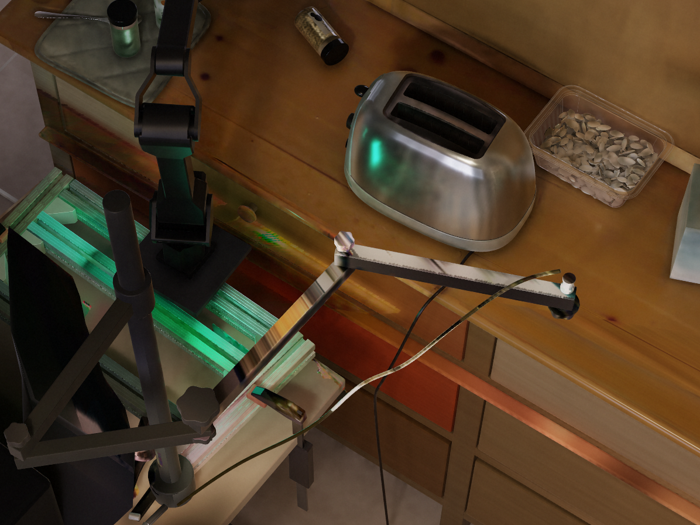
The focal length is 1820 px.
nearest to cam (the surface at (13,93)|the surface at (472,478)): the surface at (472,478)
nearest to cam (the surface at (102,86)|the surface at (317,458)): the surface at (102,86)
nearest to cam (the silver toaster at (483,179)|the surface at (538,518)): the silver toaster at (483,179)
lens-to-dark lidded jar at (122,38) distance: 273 centimetres
point-to-point distance the silver toaster at (483,179)–the surface at (42,260): 63 centimetres
camera depth of the surface at (452,98): 256 centimetres
the surface at (42,260) range from camera: 255 centimetres
